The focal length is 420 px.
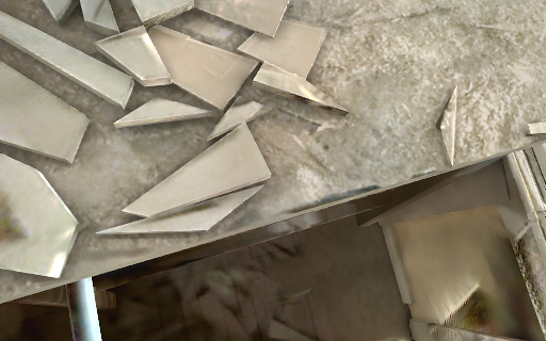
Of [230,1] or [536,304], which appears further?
[536,304]

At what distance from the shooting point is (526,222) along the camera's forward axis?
66.4 centimetres

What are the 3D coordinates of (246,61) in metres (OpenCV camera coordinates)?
(-0.026, -0.108, 0.417)

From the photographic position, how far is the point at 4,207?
0.342 meters

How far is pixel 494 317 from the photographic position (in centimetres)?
81.8

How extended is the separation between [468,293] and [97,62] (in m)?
0.843

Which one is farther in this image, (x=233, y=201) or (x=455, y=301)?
(x=455, y=301)

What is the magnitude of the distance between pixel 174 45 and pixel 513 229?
610 millimetres

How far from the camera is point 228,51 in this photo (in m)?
0.418

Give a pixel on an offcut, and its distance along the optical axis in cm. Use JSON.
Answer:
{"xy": [19, 97], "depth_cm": 36.8}

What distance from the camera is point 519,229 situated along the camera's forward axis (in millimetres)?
682

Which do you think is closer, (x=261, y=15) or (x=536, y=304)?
(x=261, y=15)

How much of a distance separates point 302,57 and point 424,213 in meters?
0.668

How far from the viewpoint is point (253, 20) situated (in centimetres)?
42.2

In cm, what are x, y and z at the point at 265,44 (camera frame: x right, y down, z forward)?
(-0.8, -12.6, 42.2)

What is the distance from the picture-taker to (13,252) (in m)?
0.334

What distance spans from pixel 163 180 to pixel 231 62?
13.6 centimetres

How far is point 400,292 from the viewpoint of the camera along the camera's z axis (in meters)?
1.218
